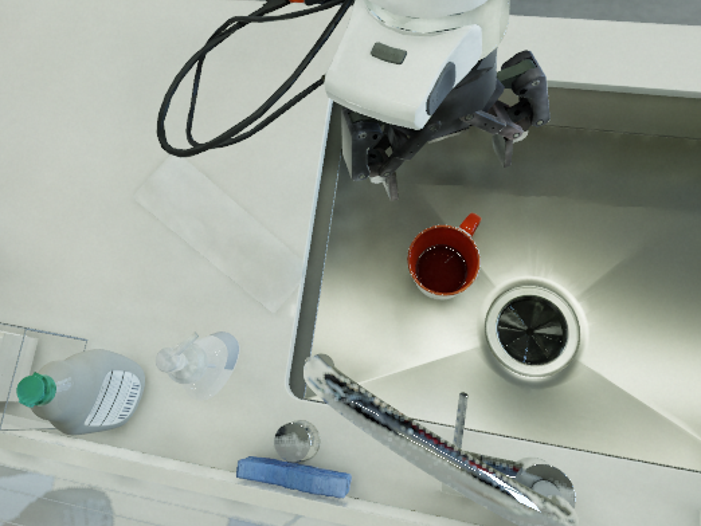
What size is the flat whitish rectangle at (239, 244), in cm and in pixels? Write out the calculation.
Actual size ≈ 23.9 cm
Endpoints: (153, 173), (294, 290)
Size in pixels = √((294 - 153)² + (290 - 173)²) = 183 px
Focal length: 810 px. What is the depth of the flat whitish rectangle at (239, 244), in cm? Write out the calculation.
Depth = focal length × actual size / size in pixels = 810 × 23.9 / 183 = 105.8 cm
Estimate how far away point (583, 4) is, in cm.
190.1
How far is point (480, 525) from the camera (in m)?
0.85
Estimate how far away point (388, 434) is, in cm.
54.8
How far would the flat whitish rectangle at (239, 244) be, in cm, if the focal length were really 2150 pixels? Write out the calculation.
Depth = focal length × actual size / size in pixels = 2150 × 23.9 / 183 = 280.8 cm
